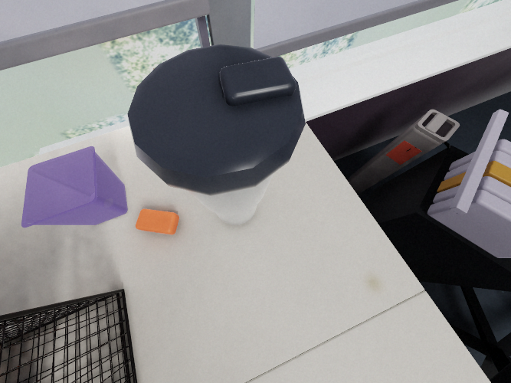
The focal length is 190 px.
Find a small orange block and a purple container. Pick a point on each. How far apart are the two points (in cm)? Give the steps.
Small orange block: at (150, 220), depth ≈ 25.7 cm
Purple container: at (60, 184), depth ≈ 25.8 cm
Difference in the image plane ≈ 13.1 cm
Depth difference = 25.8 − 25.7 = 0.1 cm
Straight-line distance = √(difference in the image plane² + depth difference²) = √(13.1² + 0.1²) = 13.1 cm
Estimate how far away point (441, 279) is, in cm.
71.1
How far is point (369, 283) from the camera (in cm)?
23.2
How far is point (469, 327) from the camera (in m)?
0.790
